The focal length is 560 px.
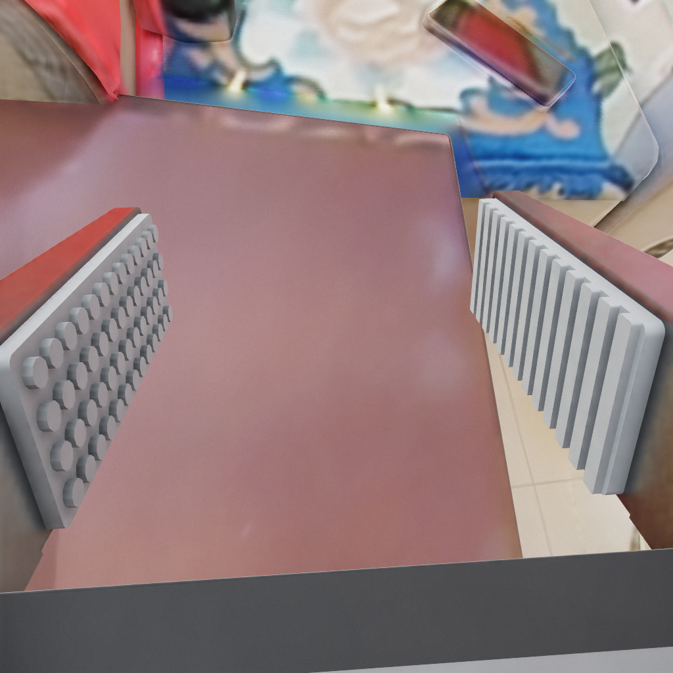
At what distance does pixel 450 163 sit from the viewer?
18.97 inches

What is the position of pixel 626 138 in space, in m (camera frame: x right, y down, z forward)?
(0.310, -0.212, 0.595)

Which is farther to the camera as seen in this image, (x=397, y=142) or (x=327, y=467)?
(x=397, y=142)

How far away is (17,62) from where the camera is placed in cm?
38.5

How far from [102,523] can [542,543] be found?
0.698m

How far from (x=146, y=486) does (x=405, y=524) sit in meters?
0.160

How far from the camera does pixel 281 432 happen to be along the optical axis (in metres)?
0.358

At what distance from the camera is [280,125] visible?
18.03 inches

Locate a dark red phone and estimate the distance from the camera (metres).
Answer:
(520,78), 0.579 metres

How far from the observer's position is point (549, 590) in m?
0.026

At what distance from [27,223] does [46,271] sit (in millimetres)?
359

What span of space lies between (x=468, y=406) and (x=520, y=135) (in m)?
0.317

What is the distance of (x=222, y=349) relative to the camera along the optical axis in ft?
1.218

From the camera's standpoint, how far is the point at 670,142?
615 millimetres

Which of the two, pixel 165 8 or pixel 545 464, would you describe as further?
pixel 545 464

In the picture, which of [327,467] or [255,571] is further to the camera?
[327,467]

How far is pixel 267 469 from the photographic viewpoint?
0.347 meters

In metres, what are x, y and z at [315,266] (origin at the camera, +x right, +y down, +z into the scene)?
(-0.016, -0.052, 0.412)
